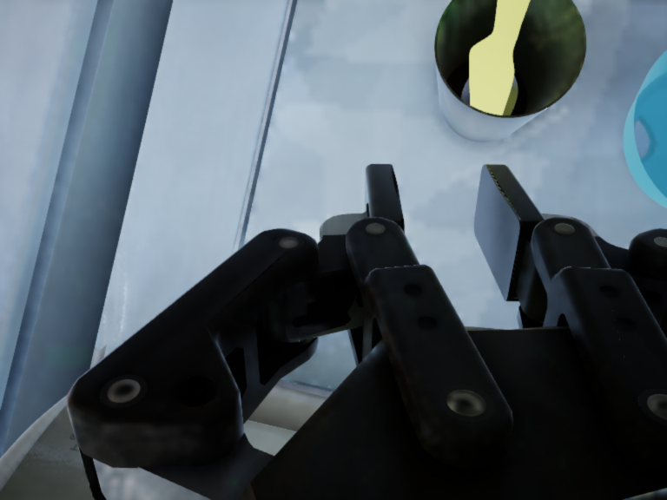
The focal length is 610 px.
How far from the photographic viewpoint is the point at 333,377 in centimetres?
41.8

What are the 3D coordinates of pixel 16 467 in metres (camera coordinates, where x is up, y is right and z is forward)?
(-0.118, -0.172, 0.330)

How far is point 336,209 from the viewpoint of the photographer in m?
0.419

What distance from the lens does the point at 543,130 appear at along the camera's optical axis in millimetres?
406

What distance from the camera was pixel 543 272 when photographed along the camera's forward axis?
0.119 metres

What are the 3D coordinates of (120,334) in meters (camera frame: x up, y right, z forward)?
(-0.059, -0.149, 0.428)

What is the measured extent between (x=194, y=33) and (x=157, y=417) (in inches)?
15.94

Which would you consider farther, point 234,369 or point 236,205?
point 236,205

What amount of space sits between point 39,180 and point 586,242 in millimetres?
419

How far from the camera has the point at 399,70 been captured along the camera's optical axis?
1.372 feet

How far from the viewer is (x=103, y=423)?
0.267ft

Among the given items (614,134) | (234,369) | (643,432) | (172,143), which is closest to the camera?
(643,432)

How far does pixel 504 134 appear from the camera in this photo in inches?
14.91

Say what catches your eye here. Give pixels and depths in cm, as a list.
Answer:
- yellow utensil (495, 81): 35.9 cm

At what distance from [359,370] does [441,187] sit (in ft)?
1.077

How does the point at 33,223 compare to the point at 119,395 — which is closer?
the point at 119,395

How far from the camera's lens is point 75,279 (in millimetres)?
519

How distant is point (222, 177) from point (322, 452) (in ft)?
1.208
